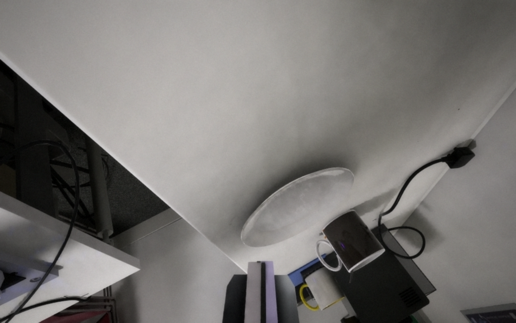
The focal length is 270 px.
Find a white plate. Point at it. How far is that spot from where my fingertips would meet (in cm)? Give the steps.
Where the fingertips would meet: at (260, 277), depth ≈ 10.7 cm
White plate: at (297, 195), depth ≈ 38.9 cm
Ahead = object depth − fingertip depth = 38.9 − 10.7 = 28.2 cm
Right of the fingertips ≈ 5.6 cm
Down from the fingertips ≈ 0.2 cm
Total distance = √(ahead² + right² + down²) = √(28.2² + 5.6² + 0.2²) = 28.8 cm
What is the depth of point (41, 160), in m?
0.540
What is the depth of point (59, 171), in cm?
78.8
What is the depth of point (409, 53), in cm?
26.6
